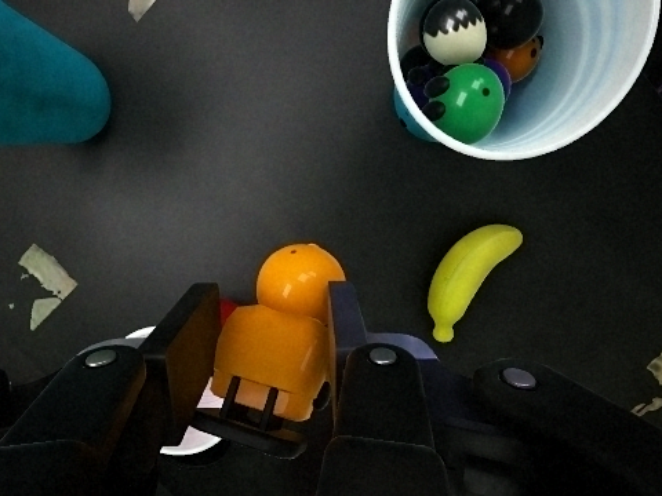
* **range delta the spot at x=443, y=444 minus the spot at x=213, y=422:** -33 mm.
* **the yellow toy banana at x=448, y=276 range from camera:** 248 mm.
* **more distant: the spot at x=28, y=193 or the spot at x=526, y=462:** The spot at x=28, y=193.
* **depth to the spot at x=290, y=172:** 264 mm.
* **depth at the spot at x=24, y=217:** 278 mm.
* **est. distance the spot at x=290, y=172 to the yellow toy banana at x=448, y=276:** 134 mm.
